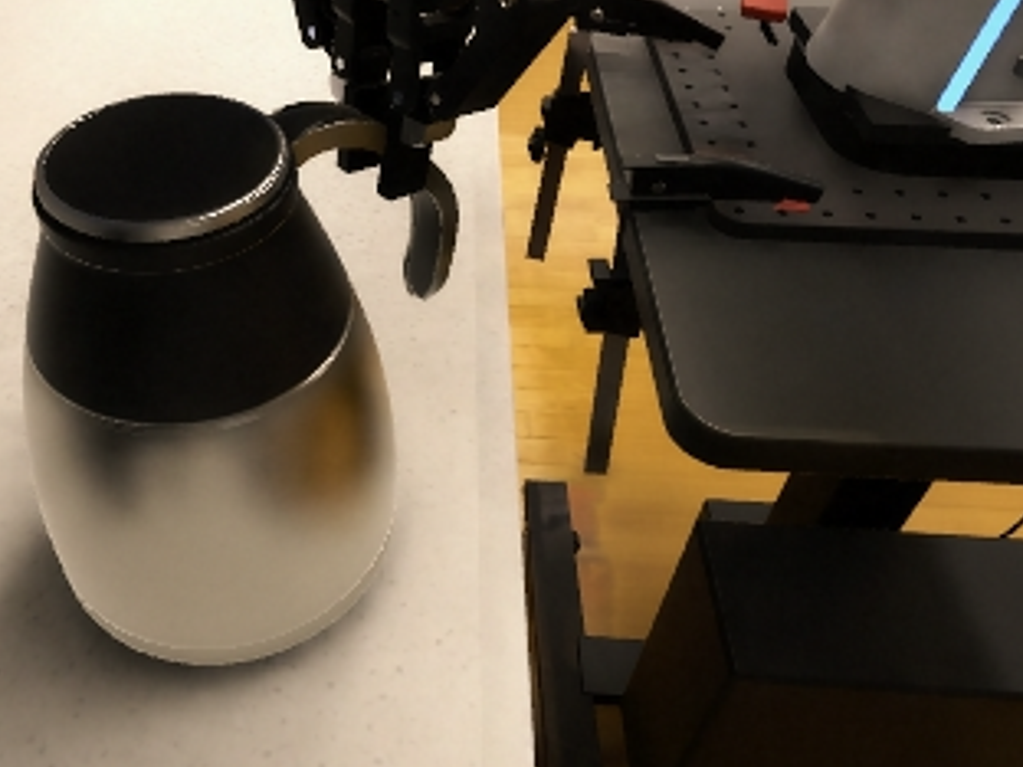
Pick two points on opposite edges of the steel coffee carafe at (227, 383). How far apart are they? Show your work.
Real size ≈ 12.9 cm
Opposite edges: (23, 390), (386, 379)
Size in pixels = √((386 - 23)² + (390 - 379)²) = 363 px
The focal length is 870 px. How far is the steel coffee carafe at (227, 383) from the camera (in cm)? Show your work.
Depth = focal length × real size / size in pixels = 870 × 12.9 / 363 = 30.9 cm
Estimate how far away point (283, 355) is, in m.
0.283
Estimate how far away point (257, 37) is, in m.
0.787
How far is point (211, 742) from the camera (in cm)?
33.3
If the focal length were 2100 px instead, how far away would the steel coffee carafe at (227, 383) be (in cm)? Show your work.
Depth = focal length × real size / size in pixels = 2100 × 12.9 / 363 = 74.6 cm
